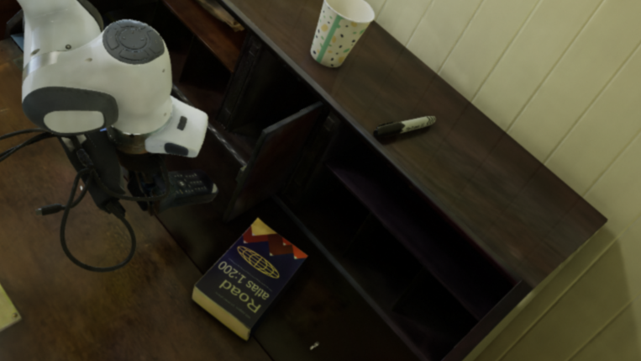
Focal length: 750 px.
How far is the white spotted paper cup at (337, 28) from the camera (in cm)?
127.8
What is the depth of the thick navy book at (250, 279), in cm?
118.8
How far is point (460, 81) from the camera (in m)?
1.391
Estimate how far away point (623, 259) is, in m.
1.255
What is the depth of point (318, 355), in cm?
116.0
